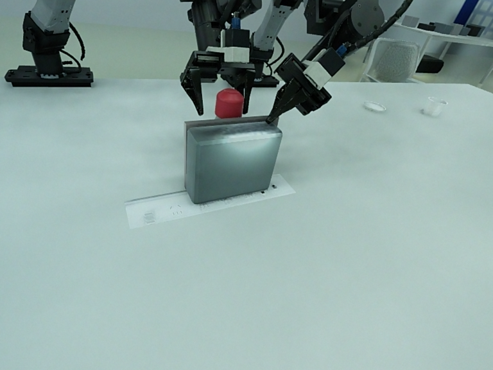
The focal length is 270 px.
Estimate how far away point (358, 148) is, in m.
0.735
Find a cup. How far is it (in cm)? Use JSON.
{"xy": [429, 108], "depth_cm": 103.3}
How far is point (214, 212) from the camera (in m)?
0.463
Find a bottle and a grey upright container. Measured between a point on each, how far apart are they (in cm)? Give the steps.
Bottle: at (233, 101), depth ~ 45.2 cm
Grey upright container: at (241, 158), depth ~ 44.4 cm
Difference across the image ~ 9.7 cm
Depth difference = 45.2 - 44.4 = 0.8 cm
Total distance = sqrt(difference across the image**2 + depth difference**2) = sqrt(9.7**2 + 0.8**2) = 9.7 cm
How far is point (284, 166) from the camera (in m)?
0.609
